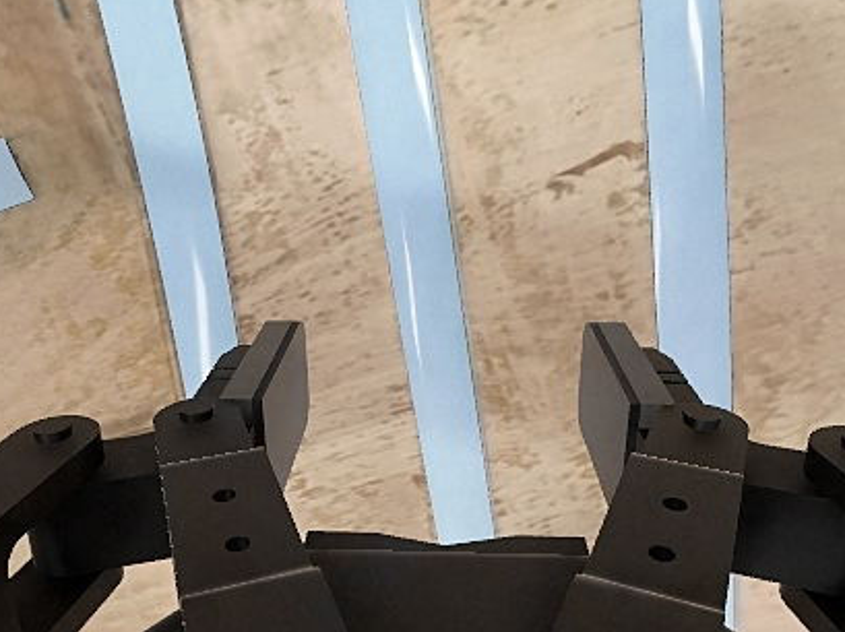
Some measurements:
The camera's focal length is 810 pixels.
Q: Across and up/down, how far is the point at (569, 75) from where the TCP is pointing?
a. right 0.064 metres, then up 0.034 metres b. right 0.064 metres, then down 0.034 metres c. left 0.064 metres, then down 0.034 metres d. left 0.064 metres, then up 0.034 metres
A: a
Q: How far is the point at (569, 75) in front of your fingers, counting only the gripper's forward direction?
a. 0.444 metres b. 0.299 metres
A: b
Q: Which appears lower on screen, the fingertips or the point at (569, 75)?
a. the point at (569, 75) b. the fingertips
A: b
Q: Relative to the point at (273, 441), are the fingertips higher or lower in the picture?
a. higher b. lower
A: a
